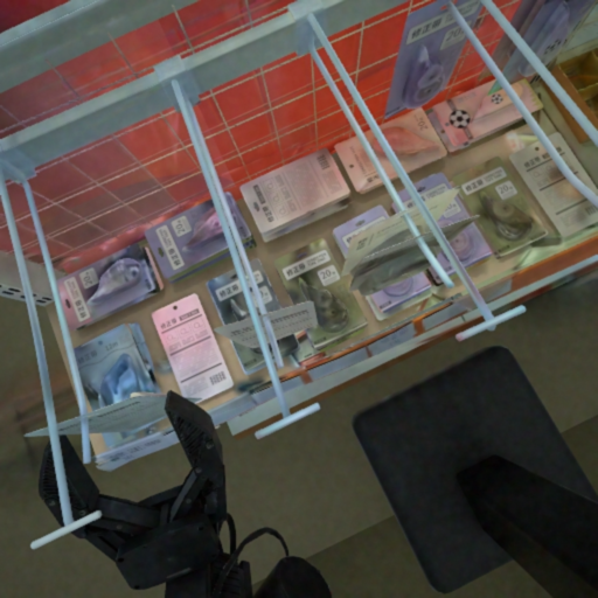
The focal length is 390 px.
Am I right that the purple pack @ (99, 296) is closer to the camera than the peg hook @ (584, 188), or not? -> no
Am I right that point (125, 575) is closer to the camera than the green pack @ (324, 291), or not? -> yes
Am I right that point (562, 181) is closer to the camera than point (439, 39), or not? -> no
Am I right that point (196, 500) is closer to the camera than point (380, 150), or not? -> yes
Am I right that point (571, 125) is closer to the camera than point (556, 480), or not? -> yes
